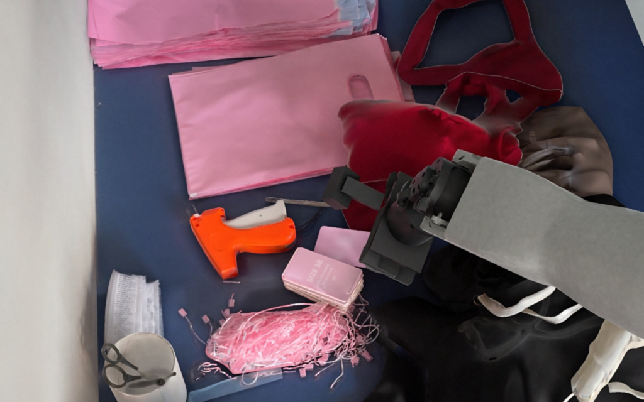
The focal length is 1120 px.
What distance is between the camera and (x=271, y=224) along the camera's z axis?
1.396 meters

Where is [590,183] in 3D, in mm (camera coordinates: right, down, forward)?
(328, -21, 1364)

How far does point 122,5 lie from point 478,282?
0.688m

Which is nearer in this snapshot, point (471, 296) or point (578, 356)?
point (578, 356)

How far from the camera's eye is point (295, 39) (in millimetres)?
1593

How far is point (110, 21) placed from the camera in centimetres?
159.9

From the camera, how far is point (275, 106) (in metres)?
1.515

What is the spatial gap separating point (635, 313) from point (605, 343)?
0.687 feet

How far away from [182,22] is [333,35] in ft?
0.711

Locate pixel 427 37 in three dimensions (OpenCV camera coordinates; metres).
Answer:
(0.150, -0.231, 1.576)

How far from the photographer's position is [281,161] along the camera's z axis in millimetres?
1461

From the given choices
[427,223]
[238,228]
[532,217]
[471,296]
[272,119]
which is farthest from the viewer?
[272,119]

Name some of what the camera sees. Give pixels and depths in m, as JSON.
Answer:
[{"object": "pink bag", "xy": [289, 114], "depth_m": 1.506}]

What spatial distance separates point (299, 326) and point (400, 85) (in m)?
0.409

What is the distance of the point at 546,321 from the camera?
1.196m

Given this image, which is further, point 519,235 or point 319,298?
point 319,298

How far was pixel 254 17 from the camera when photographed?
1.600 metres

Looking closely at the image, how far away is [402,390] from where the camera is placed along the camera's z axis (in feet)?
4.103
